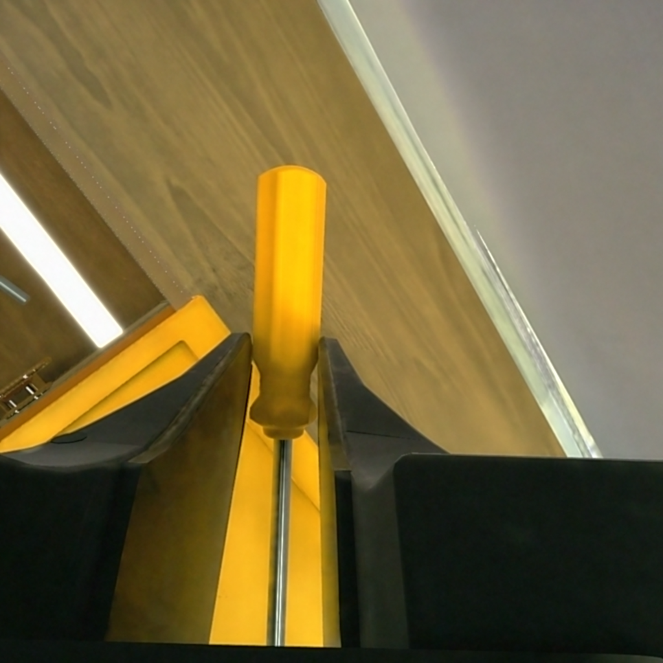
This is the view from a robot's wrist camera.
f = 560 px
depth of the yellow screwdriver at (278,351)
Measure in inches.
5.5
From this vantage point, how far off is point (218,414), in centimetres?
10.8
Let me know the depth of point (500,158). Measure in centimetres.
36.0
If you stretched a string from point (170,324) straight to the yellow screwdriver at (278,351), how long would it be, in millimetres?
65
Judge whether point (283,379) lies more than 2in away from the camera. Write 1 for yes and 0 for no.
1
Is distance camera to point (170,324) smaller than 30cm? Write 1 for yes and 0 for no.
1
